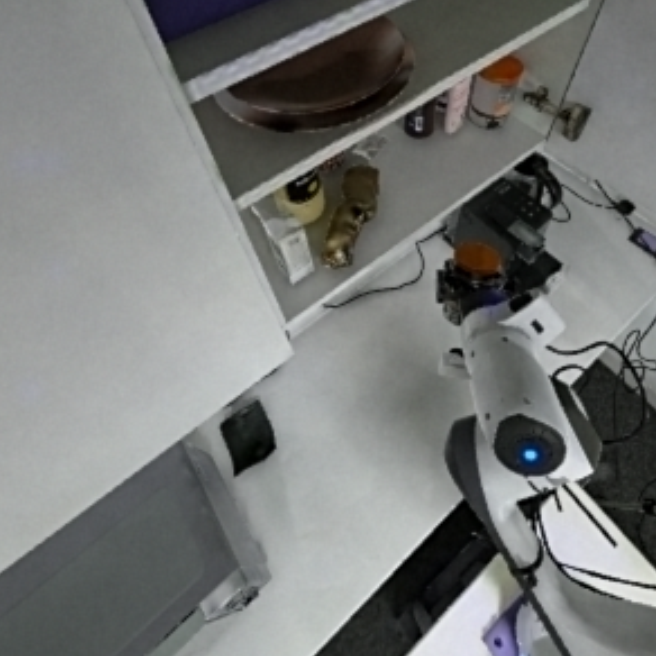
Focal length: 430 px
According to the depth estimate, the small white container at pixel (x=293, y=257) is 0.588 m from the camera.
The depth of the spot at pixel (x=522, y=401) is 0.475 m.
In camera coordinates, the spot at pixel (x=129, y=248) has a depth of 0.308 m.
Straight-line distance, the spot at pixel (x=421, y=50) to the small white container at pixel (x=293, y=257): 0.317 m.
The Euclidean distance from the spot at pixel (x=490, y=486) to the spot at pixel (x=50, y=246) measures 0.520 m.
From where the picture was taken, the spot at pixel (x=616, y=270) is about 1.306 m away.
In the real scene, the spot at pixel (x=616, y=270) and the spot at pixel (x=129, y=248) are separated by 1.452 m, point to point.
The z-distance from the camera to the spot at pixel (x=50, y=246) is 0.270 m.
